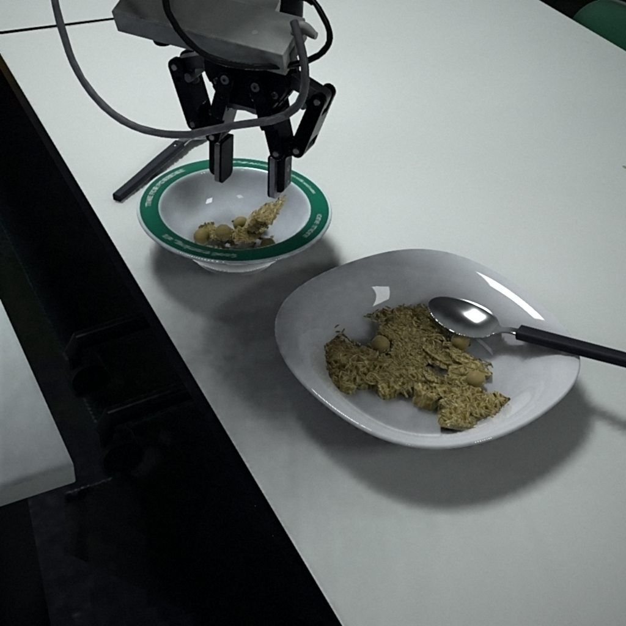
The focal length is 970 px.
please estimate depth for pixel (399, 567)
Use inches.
23.9 inches
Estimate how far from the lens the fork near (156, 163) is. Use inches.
37.4 inches
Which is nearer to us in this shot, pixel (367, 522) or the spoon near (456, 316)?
Pixel (367, 522)
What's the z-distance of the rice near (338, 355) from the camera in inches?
29.1 inches
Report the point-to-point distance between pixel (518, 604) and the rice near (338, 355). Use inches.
9.1 inches
